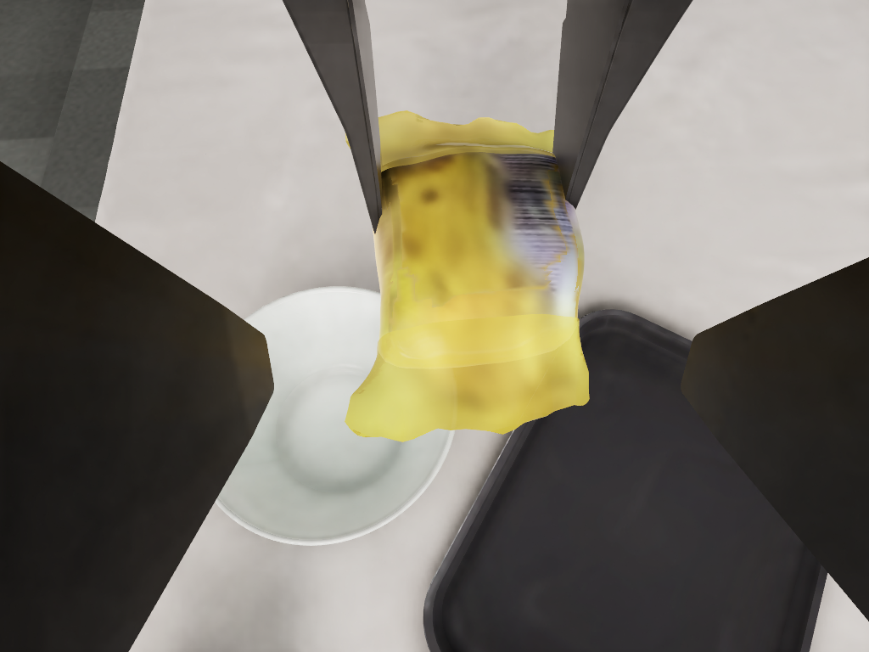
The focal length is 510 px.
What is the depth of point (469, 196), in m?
0.154
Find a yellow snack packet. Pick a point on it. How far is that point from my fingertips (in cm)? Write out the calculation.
Where the fingertips would meet: at (478, 359), depth ≈ 9.1 cm
Yellow snack packet: at (479, 215), depth ≈ 15.1 cm
Forward = object depth - fingertip depth = 15.1 - 9.1 = 6.0 cm
Right of the fingertips ≈ 0.6 cm
Down from the fingertips ≈ -3.9 cm
Distance = sqrt(forward^2 + right^2 + down^2) = sqrt(6.0^2 + 0.6^2 + (-3.9)^2) = 7.2 cm
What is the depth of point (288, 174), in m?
0.350
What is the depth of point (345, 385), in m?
0.281
